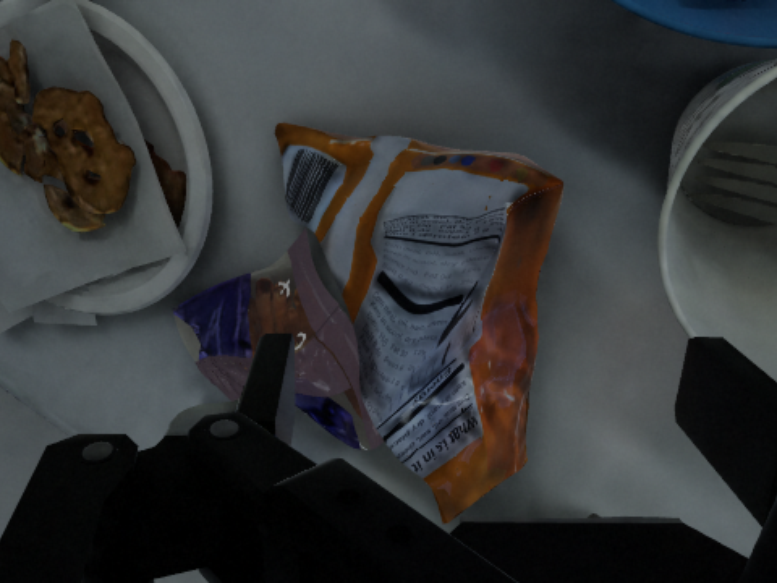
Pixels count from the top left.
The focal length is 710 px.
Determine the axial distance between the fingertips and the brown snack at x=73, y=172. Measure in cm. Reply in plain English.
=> The along-axis distance from the fingertips to the brown snack at x=73, y=172 works out to 17.7 cm.
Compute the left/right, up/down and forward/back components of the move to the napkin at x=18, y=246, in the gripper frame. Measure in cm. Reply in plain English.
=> The fingertips will meet the napkin at x=18, y=246 after a gripper-frame move of 19.1 cm to the left, 3.1 cm down and 18.0 cm forward.
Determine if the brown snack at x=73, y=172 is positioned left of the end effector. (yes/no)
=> Yes.
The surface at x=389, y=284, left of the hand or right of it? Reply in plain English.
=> The side of the gripper that the surface at x=389, y=284 is on is the left.
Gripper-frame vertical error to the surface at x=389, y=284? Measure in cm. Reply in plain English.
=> The TCP, moving up or down in gripper coordinates to center on the surface at x=389, y=284, needs to go 1.6 cm down.
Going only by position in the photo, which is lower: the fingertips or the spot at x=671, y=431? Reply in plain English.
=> The spot at x=671, y=431 is lower in the photo.
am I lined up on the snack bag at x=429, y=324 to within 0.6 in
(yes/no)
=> No.
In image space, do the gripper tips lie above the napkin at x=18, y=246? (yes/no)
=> No.
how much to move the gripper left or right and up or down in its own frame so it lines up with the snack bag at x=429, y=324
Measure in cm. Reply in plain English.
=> The in-plane displacement from the gripper axis to the snack bag at x=429, y=324 amounts to 0.1 cm to the left and 2.8 cm down.
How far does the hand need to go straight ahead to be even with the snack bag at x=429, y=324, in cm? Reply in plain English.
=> The approach-axis offset between the TCP and the snack bag at x=429, y=324 is 7.8 cm.
